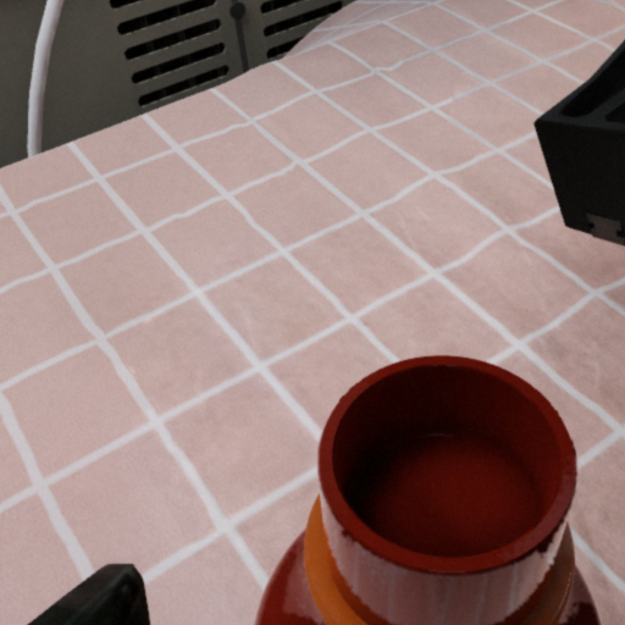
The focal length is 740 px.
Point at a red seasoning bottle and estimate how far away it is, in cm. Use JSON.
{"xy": [437, 610], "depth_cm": 6.6}
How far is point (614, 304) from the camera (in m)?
0.27
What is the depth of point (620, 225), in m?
0.10
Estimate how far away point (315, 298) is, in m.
0.28
